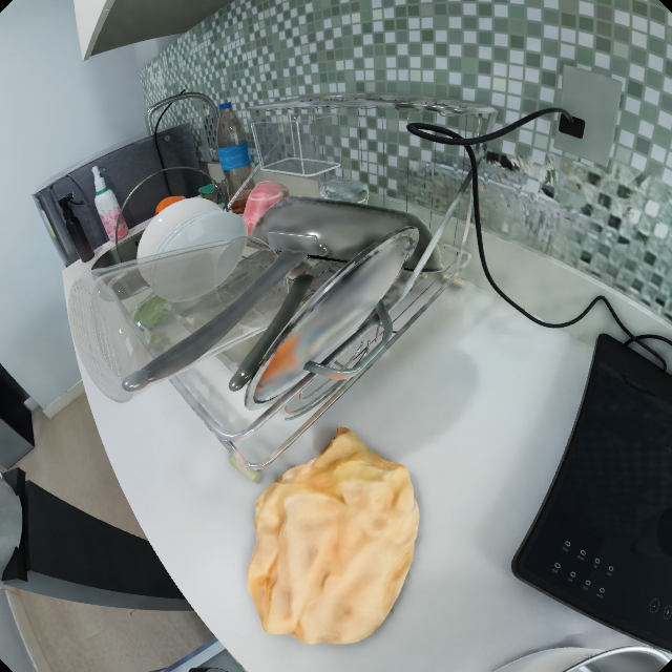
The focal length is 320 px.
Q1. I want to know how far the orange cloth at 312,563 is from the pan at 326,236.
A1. ~29.0 cm

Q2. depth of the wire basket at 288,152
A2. ~39.6 cm

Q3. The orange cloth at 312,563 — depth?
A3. ~21.6 cm

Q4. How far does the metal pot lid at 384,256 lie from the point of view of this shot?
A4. ~19.8 cm

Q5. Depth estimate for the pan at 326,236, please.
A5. ~29.5 cm

